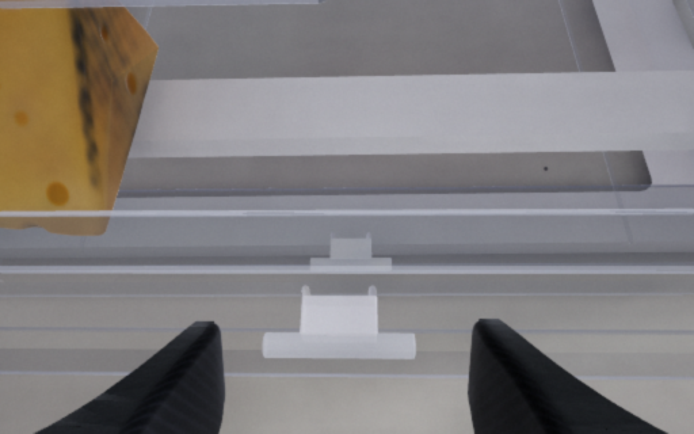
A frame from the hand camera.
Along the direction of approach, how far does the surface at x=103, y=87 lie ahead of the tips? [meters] Roughly 0.042 meters ahead of the tips.
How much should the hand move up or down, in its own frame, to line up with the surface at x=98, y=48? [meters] The up/down move of the end effector in its own frame that lines it up with the surface at x=98, y=48 is 0.063 meters up.
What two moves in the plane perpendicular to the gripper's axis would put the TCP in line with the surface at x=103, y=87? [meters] Move 0.063 meters to the left and 0.054 meters up.
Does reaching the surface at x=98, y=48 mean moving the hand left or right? For the surface at x=98, y=48, it's left.
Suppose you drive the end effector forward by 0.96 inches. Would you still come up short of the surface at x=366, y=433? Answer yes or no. Yes
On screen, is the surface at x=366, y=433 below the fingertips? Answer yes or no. Yes.
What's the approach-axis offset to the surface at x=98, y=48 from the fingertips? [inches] Around 1.7 inches to go.
